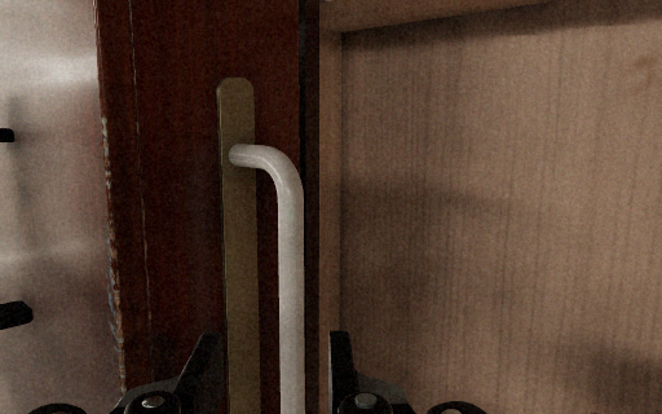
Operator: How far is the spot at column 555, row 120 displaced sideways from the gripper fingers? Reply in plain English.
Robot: Best guess: 12.8 cm right.
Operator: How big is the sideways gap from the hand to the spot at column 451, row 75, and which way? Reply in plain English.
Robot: Just about 8.8 cm right.
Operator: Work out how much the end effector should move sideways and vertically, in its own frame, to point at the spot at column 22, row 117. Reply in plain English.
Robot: The gripper should go 12.2 cm left and 7.4 cm up.
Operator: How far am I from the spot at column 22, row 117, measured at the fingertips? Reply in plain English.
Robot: The gap is 17.0 cm.
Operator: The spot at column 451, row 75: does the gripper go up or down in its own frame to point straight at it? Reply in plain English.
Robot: Shift up.
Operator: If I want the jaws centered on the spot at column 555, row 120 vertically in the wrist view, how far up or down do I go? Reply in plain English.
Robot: Estimate: 7.2 cm up.
